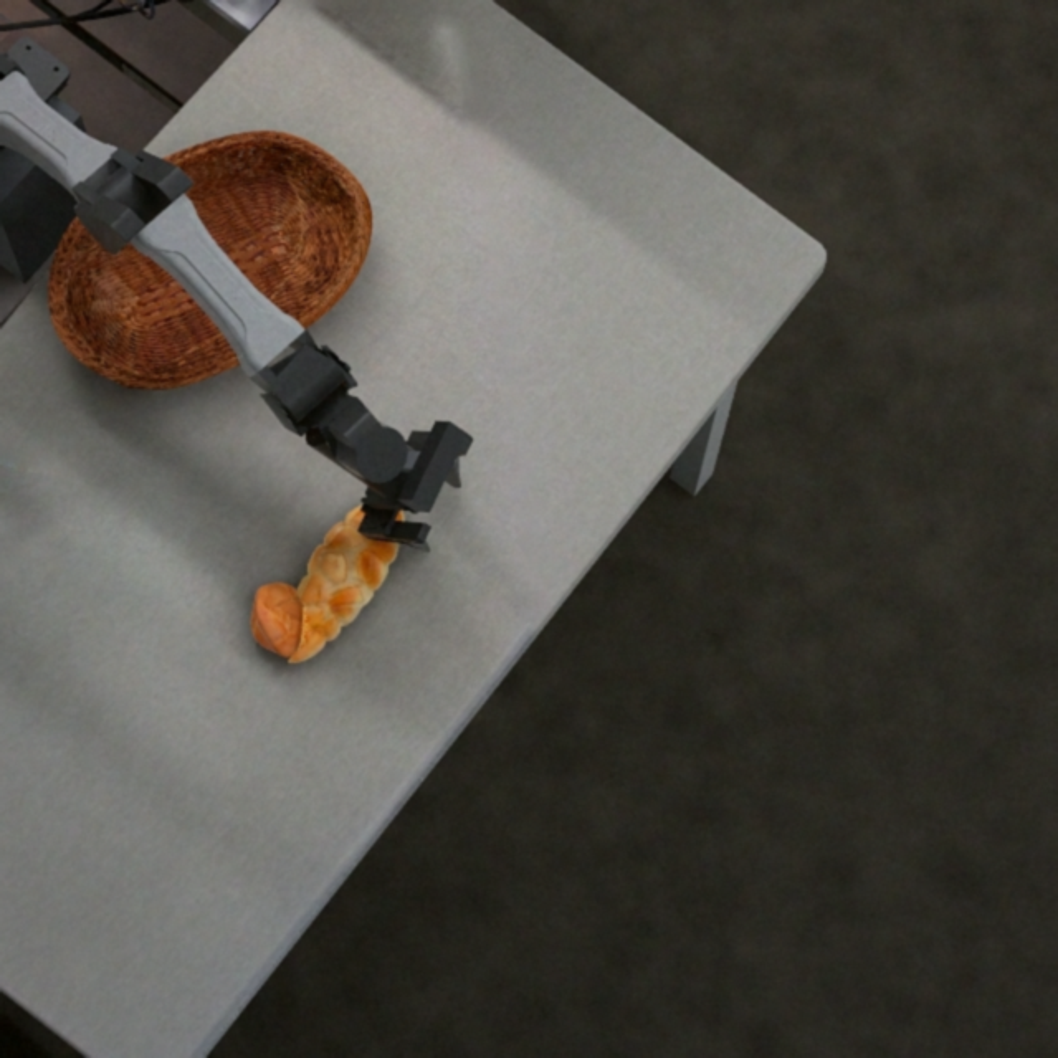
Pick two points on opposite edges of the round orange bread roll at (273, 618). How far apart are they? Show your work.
Actual size ≈ 5.3 cm
Edge pixels: (251, 617), (302, 621)
Size in pixels = √((302 − 251)² + (621 − 617)²) = 51 px
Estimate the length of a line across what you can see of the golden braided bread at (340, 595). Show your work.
Actual size ≈ 6.9 cm
Edge pixels: (307, 571), (360, 610)
Size in pixels = √((360 − 307)² + (610 − 571)²) = 66 px
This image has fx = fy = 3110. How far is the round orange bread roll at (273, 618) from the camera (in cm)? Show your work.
Distance from the camera = focal length × actual size ÷ size in pixels = 3110 × 5.3 ÷ 51 = 323.2 cm
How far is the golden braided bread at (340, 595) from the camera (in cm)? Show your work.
Distance from the camera = focal length × actual size ÷ size in pixels = 3110 × 6.9 ÷ 66 = 325.1 cm
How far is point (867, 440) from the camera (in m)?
4.138
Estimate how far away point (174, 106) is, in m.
4.247
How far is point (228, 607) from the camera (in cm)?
324.1
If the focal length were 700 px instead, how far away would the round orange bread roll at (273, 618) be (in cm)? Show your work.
Distance from the camera = focal length × actual size ÷ size in pixels = 700 × 5.3 ÷ 51 = 72.7 cm
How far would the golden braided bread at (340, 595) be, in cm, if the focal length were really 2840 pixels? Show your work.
Distance from the camera = focal length × actual size ÷ size in pixels = 2840 × 6.9 ÷ 66 = 296.9 cm
